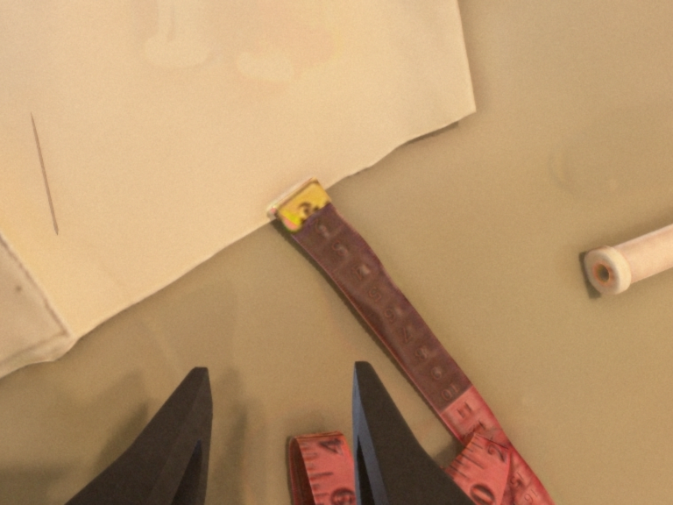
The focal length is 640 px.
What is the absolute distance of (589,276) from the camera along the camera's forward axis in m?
0.261

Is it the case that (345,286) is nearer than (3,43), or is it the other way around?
(3,43)

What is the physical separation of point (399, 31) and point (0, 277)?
0.157 m

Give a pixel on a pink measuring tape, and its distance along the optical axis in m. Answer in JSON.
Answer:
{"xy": [305, 207], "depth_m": 0.219}

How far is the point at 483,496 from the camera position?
22.1cm

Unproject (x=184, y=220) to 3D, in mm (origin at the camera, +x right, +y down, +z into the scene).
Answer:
(-50, -11, 210)

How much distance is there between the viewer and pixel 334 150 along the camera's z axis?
0.225 meters

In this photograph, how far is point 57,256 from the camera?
7.79 inches

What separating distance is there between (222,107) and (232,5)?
0.111ft

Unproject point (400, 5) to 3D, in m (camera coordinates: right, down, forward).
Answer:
(0.023, -0.088, 0.228)

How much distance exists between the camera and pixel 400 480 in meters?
0.092

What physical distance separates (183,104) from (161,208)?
0.114ft

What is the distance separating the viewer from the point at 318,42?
22.1 cm

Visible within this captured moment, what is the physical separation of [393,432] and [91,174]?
14.0 cm

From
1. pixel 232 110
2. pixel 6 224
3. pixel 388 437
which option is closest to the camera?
pixel 388 437

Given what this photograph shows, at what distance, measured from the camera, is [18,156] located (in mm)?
193

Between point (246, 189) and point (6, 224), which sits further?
point (246, 189)

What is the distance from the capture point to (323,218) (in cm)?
22.2
